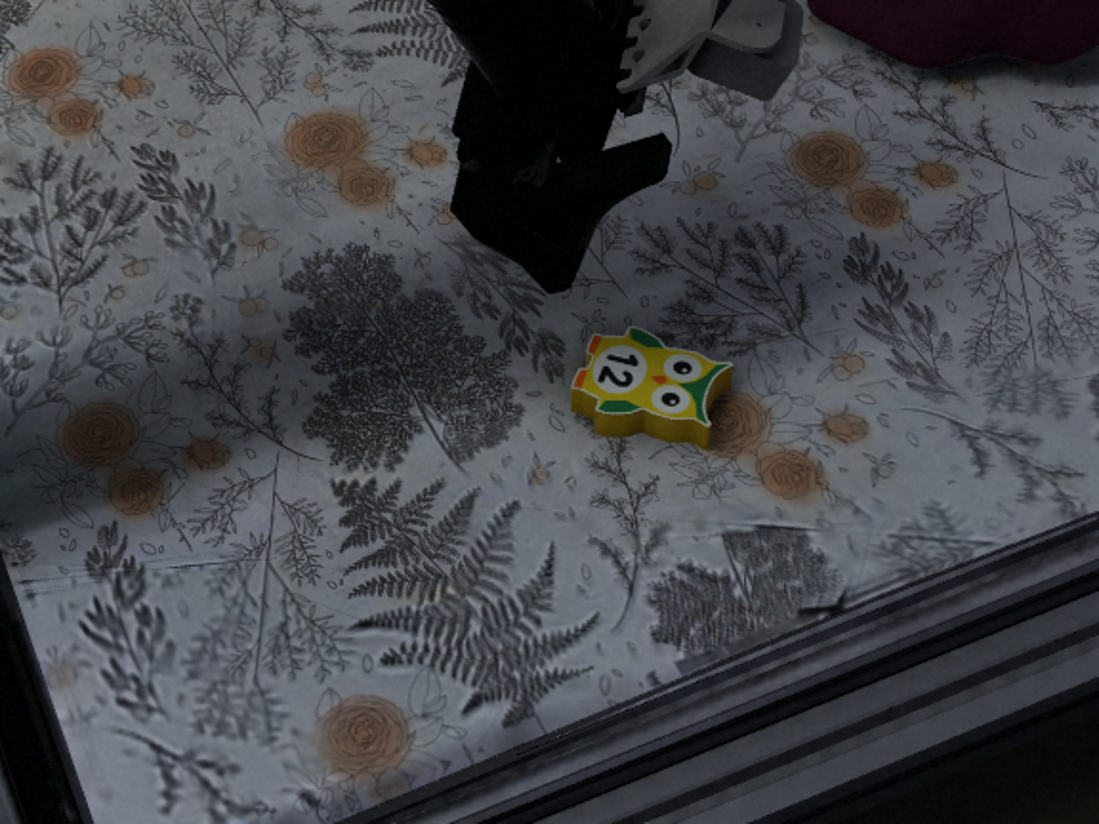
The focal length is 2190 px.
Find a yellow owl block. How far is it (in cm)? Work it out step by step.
Position in the image: (666, 393)
Endpoints: (581, 368), (707, 412)
Size in the image = sqrt((707 - 581)**2 + (412 - 368)**2) = 133 px
Physical size ~ 6.5 cm
Depth = focal length * physical size / size in the image = 2190 * 6.5 / 133 = 107.0 cm
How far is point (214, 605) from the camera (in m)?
1.013
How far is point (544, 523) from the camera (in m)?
1.027
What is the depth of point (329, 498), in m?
1.045
